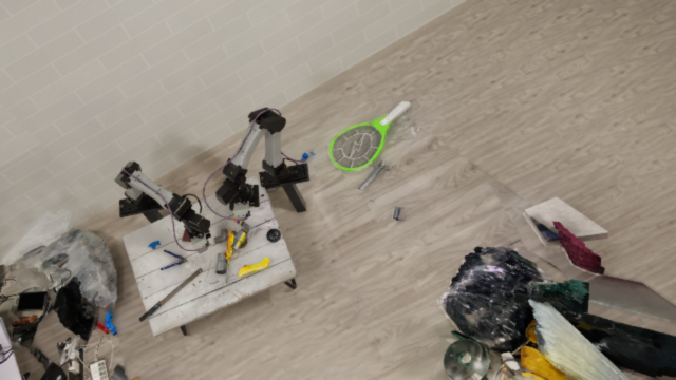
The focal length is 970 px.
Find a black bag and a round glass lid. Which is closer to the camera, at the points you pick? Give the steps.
Black bag: at (68, 296), depth ~ 417.7 cm
Round glass lid: at (464, 362), depth ~ 365.5 cm
Depths: 365.5 < 417.7
Closer: round glass lid
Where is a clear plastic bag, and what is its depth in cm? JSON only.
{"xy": [95, 252], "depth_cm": 424.6}
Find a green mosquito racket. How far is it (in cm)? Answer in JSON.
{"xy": [353, 143], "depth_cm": 438.5}
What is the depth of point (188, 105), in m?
4.224
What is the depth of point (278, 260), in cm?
386.9
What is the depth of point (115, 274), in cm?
420.4
